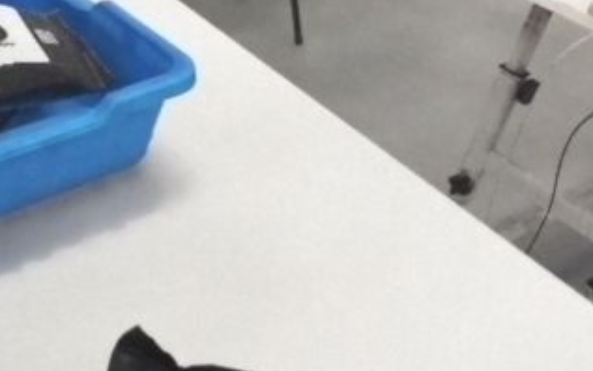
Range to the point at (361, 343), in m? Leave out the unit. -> 0.422
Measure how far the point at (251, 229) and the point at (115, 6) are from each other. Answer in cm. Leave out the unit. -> 18.2
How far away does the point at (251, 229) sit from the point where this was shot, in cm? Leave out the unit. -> 47.5
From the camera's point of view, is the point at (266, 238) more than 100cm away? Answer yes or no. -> No.
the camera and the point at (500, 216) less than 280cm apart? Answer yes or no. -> Yes.
